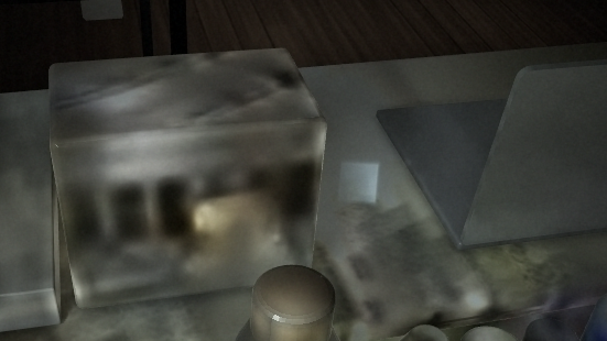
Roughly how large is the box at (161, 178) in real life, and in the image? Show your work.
Actual size ≈ 18.8 cm
Endpoints: (56, 186), (322, 167)
Size in pixels = √((322 − 56)² + (186 − 167)²) = 267 px
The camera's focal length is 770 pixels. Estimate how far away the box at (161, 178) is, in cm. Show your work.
Depth = focal length × actual size ÷ size in pixels = 770 × 18.8 ÷ 267 = 54.2 cm
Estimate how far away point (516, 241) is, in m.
0.679
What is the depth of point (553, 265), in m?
0.664
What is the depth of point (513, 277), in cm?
65.0
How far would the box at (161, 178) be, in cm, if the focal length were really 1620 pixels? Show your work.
Depth = focal length × actual size ÷ size in pixels = 1620 × 18.8 ÷ 267 = 114.1 cm
